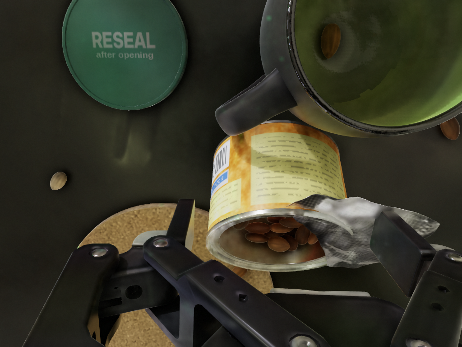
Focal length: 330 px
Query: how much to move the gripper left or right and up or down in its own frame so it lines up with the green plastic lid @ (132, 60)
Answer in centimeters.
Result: Left: 9.2 centimeters and up: 7.1 centimeters
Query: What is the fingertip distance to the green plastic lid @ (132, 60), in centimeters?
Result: ~14.8 centimeters
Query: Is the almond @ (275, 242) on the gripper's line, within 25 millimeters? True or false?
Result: False
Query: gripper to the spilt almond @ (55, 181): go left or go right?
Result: Left
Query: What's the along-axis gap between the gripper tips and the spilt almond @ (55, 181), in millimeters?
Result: ~90 millimeters
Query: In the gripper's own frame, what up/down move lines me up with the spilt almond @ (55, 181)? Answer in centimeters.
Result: Down: 1.9 centimeters
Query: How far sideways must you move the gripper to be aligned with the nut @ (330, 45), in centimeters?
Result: Right: 4.1 centimeters
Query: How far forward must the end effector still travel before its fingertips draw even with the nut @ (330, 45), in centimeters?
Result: ~7.4 centimeters
